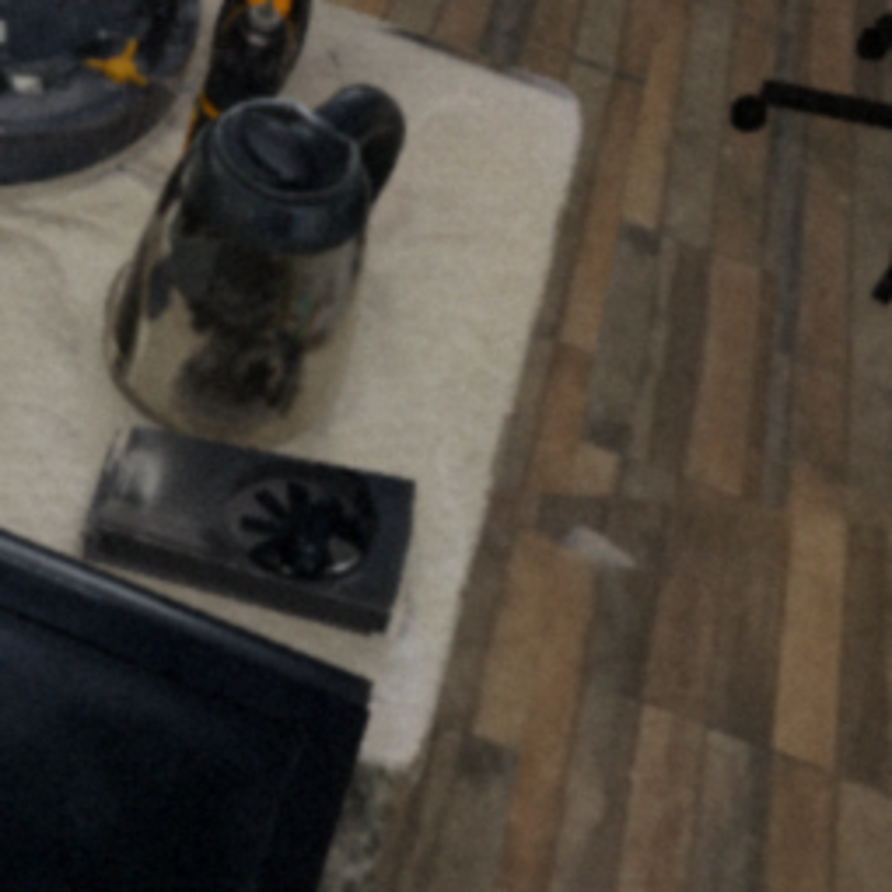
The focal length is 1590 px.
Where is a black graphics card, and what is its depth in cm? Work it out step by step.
Pixel: (162, 512)
Endpoints: (98, 485), (404, 562)
Size in the image = sqrt((404 - 98)^2 + (562 - 485)^2) = 316 px
Actual size: about 18.0 cm
Distance from the camera = focal length * actual size / size in the image = 1590 * 18.0 / 316 = 90.6 cm
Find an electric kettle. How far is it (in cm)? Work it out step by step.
Pixel: (246, 197)
Endpoints: (144, 227), (363, 281)
Size in the image = sqrt((363 - 144)^2 + (281 - 227)^2) = 226 px
Actual size: about 13.0 cm
Distance from the camera = focal length * actual size / size in the image = 1590 * 13.0 / 226 = 91.5 cm
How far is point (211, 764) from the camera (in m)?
0.778
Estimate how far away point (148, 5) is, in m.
1.137
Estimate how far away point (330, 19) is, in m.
1.276
